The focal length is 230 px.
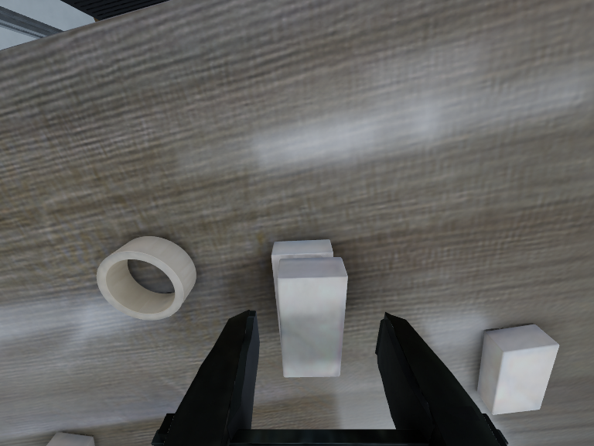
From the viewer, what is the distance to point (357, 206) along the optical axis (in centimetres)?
11.3

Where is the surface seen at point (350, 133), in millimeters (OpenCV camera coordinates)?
(23, -38, 100)

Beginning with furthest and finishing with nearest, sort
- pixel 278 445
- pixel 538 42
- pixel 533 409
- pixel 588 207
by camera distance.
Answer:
pixel 533 409 > pixel 588 207 > pixel 538 42 > pixel 278 445

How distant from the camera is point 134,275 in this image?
5.11 inches

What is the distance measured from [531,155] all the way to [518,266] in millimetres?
60

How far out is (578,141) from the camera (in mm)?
101

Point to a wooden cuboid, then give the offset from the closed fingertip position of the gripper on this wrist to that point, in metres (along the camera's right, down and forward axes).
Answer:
(315, 352), offset (-0.001, 0.012, 0.005)

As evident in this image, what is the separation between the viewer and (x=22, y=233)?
0.12m

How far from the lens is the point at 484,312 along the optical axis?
13.8 cm

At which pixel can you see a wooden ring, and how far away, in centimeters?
(172,261), 11.2 centimeters

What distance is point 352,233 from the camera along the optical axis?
11.9cm

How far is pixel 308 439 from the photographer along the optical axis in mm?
66

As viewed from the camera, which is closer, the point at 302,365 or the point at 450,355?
the point at 302,365

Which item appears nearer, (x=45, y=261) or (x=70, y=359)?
(x=45, y=261)

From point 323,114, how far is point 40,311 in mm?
197

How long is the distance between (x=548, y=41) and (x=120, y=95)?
0.547ft

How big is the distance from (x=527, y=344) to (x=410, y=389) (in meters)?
0.11

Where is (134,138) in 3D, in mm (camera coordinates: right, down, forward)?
(-71, -36, 102)

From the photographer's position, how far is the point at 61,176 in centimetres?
10.8
